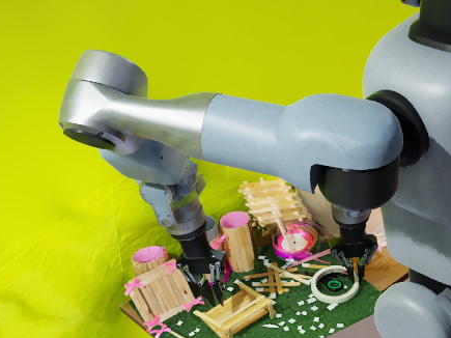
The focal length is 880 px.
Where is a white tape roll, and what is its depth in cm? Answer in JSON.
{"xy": [340, 299], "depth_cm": 174.0}
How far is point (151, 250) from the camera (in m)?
1.768
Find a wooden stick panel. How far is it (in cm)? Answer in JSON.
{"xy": [278, 209], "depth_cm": 190.2}
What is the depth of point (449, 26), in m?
1.086
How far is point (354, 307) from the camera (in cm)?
174.0
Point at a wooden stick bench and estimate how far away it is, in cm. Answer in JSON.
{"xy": [256, 310], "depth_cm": 169.0}
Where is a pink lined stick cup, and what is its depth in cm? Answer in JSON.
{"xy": [242, 262], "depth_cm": 182.9}
